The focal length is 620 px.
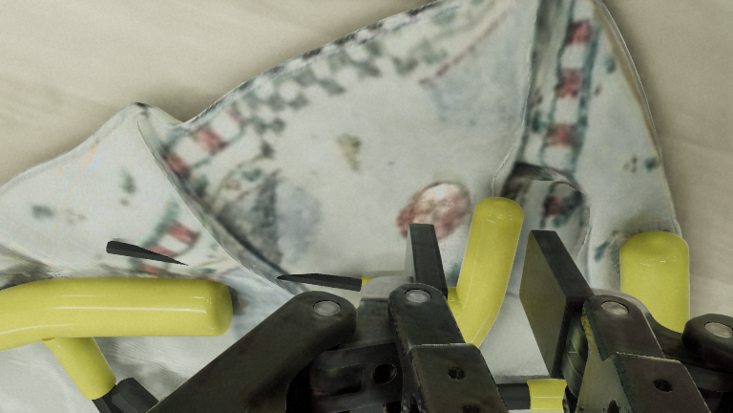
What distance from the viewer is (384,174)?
0.580 ft

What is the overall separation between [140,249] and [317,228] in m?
0.05

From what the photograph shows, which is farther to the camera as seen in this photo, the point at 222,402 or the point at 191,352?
the point at 191,352

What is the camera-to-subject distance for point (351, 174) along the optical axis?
0.18m

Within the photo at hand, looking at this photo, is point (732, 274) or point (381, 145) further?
point (732, 274)

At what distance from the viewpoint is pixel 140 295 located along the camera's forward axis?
0.20m

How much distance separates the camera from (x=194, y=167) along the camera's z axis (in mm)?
176

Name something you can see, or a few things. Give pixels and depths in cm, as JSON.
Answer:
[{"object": "small yellow hex key", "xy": [478, 315], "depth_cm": 19.8}, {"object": "large yellow hex key", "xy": [64, 306], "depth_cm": 20.6}]

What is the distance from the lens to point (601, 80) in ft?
0.54

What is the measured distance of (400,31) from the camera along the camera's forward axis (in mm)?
152

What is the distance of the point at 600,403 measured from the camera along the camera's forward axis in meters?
0.11

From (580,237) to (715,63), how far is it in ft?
0.20

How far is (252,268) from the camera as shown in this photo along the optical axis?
0.616 ft

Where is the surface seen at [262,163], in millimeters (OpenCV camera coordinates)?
(-29, -12, 176)

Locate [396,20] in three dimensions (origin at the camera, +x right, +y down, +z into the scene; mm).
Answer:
(7, -46, 153)

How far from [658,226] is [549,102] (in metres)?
0.06

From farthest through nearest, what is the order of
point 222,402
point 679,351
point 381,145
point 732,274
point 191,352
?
1. point 191,352
2. point 732,274
3. point 381,145
4. point 679,351
5. point 222,402
